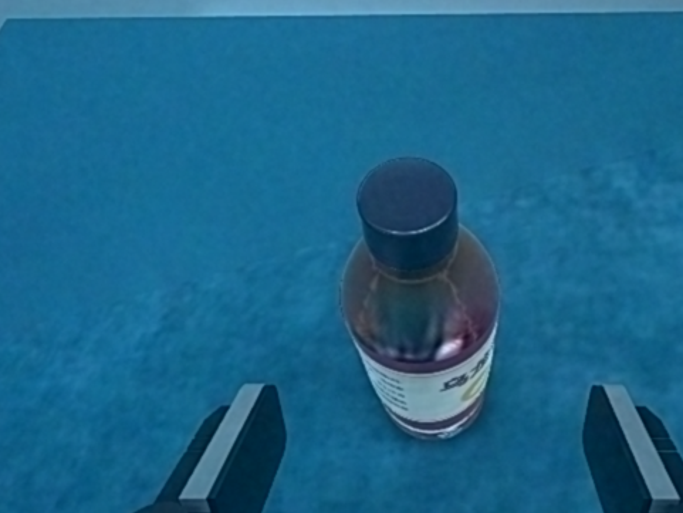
Can you see whether the brown tea bottle @ [435, 373] or the spot at [178, 192] is farther from the camera?

spot at [178, 192]

Can you estimate how far the brown tea bottle @ [435, 373] is from the spot at [144, 164], in cm? Number only.

35

How far would I have to move to get from the spot at [155, 373] to the spot at [413, 463] in a straight line, in cm? Number only.

18

How far does the camera sit from the spot at [413, 463], in cm? Number only.

28

